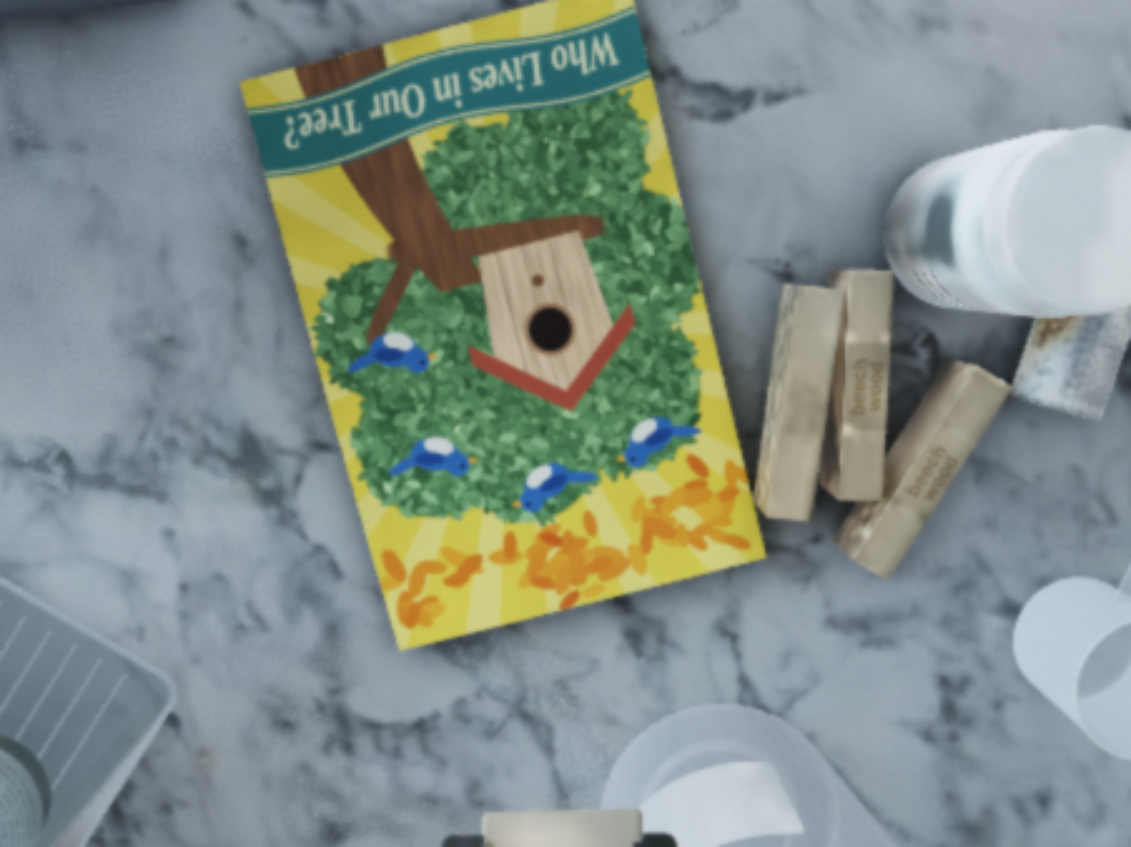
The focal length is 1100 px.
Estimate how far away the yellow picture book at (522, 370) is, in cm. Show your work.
Physical span ~ 19.5 cm
Endpoints: (434, 30), (583, 603)
Apparent span = sqrt((583 - 434)**2 + (603 - 30)**2) = 592 px
Depth = focal length * physical span / apparent span = 1100 * 19.5 / 592 = 36.2 cm
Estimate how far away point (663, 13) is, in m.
0.36
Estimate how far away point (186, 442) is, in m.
0.38
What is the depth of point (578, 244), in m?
0.36
